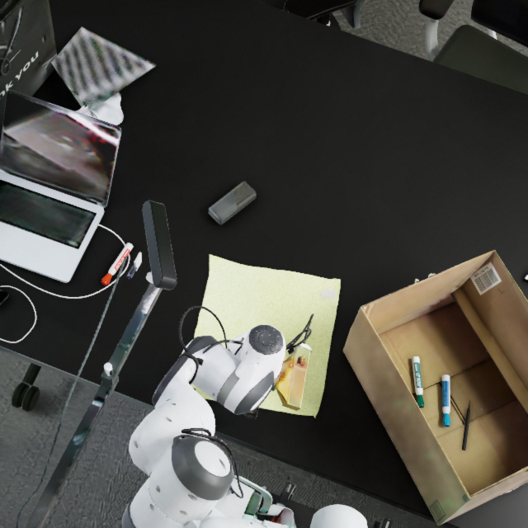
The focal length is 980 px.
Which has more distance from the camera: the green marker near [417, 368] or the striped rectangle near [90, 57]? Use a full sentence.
Of the striped rectangle near [90, 57] and the green marker near [417, 368], the camera is farther from the striped rectangle.

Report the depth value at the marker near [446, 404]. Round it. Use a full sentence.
The distance between the lens and the marker near [446, 404] is 2.3 metres.

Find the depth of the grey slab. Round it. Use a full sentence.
The grey slab sits 2.5 metres from the camera.

